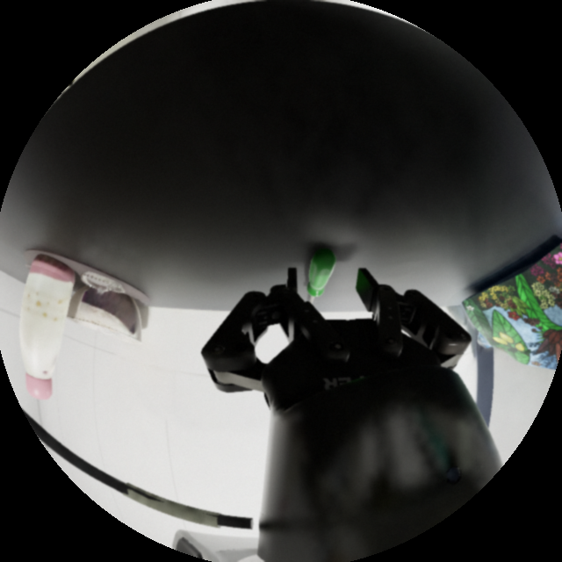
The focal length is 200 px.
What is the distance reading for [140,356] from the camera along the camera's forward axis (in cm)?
43.6

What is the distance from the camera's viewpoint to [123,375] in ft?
1.356

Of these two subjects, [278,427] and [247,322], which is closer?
[278,427]

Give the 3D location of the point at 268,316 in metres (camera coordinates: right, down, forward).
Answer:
(-0.008, 0.022, 0.122)

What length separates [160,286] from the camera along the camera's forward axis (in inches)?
12.29

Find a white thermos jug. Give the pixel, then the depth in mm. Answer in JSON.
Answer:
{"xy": [62, 279], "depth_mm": 193}

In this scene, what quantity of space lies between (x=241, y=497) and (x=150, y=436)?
29.9 cm

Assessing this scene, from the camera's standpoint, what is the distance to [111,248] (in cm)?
18.0

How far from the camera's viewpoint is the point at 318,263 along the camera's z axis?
179mm

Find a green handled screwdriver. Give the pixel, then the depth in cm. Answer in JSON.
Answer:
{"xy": [318, 278], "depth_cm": 20.2}

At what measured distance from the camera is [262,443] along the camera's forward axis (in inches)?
14.24

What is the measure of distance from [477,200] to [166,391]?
65.7 centimetres

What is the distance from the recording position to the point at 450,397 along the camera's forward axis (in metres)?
0.028

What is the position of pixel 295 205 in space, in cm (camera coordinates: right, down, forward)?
(1.0, -5.3, 13.4)

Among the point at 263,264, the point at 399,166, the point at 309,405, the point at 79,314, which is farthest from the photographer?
the point at 79,314

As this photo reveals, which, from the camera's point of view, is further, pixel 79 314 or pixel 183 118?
pixel 79 314

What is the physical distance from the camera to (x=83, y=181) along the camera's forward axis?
0.083 meters

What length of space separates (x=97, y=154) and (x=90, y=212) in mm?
76

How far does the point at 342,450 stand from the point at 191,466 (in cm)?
60.4

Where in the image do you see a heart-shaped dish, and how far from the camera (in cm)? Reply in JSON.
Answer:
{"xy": [97, 283], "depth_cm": 28.4}
